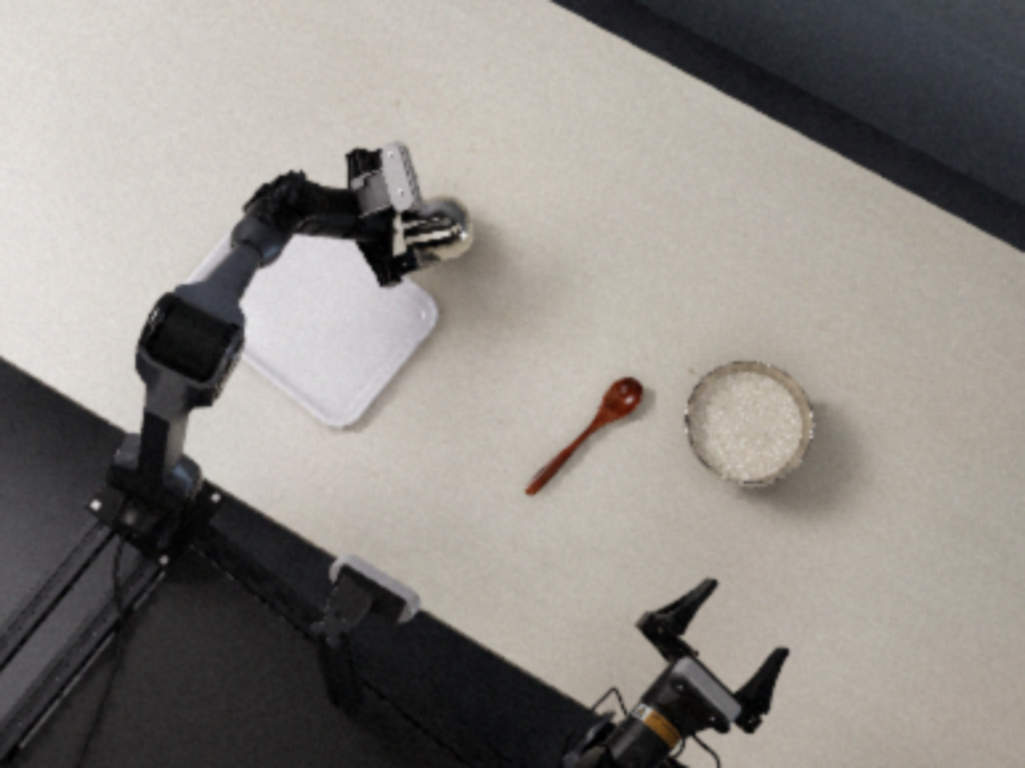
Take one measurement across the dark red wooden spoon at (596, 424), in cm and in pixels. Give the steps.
Actual span ≈ 18.3 cm
Edge pixels: (527, 494), (639, 381)
Span in the image = √((639 − 527)² + (494 − 381)²) = 159 px
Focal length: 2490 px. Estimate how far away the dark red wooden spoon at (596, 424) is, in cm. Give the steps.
Depth = focal length × actual span ÷ span in the image = 2490 × 18.3 ÷ 159 = 286.6 cm
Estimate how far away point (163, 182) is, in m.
2.979
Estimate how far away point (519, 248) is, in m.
2.917
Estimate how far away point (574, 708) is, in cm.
350.7
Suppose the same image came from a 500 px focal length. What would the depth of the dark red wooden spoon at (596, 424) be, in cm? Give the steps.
Depth = focal length × actual span ÷ span in the image = 500 × 18.3 ÷ 159 = 57.5 cm
